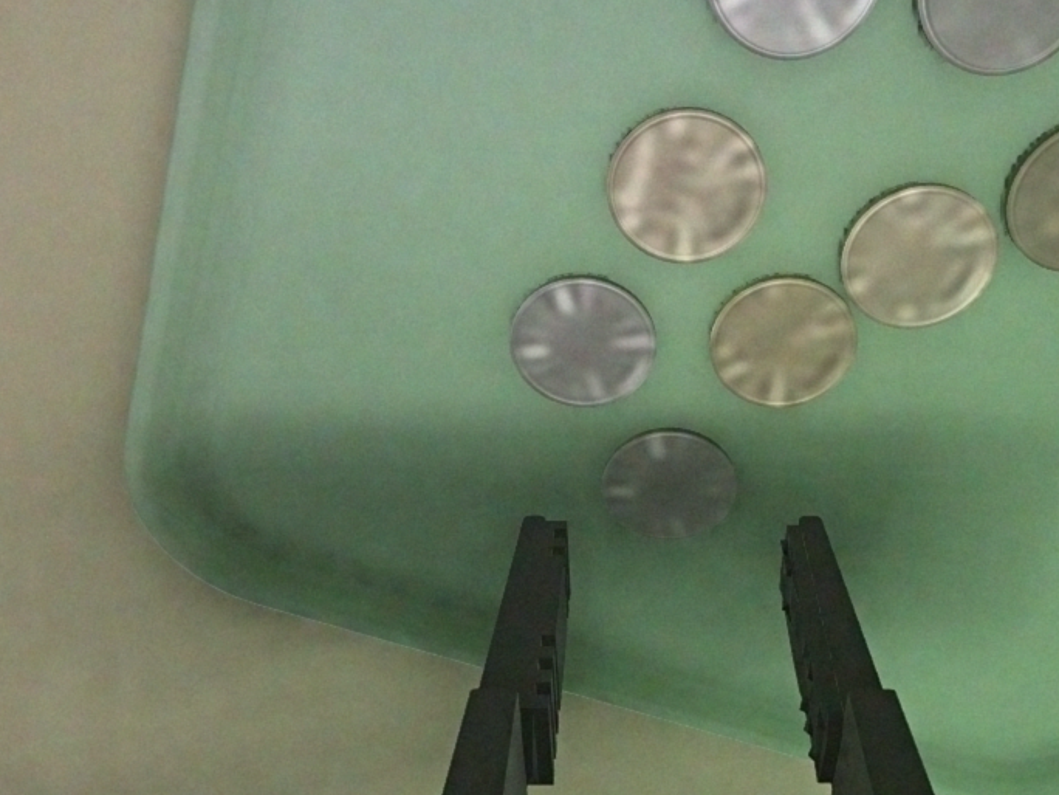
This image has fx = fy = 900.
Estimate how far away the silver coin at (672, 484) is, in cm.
16.1
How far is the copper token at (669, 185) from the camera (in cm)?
13.4
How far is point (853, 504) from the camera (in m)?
0.163
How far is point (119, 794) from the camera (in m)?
0.208
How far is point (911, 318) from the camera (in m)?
0.142
